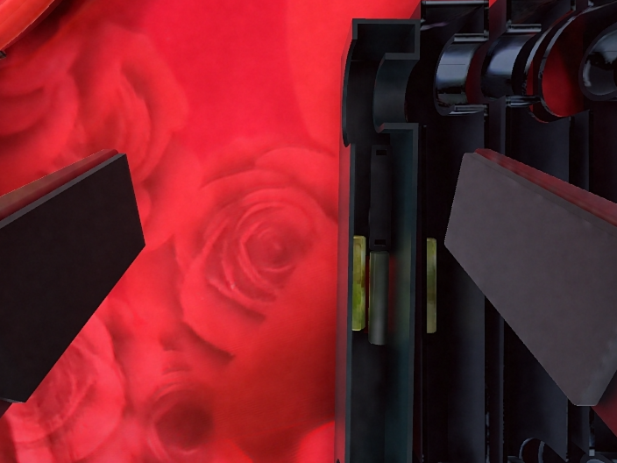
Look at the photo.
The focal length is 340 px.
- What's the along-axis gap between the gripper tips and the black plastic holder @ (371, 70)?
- 0.063 m
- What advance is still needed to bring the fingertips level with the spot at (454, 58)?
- 0.045 m
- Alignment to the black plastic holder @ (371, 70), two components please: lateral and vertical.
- right: 0.032 m, up: 0.032 m
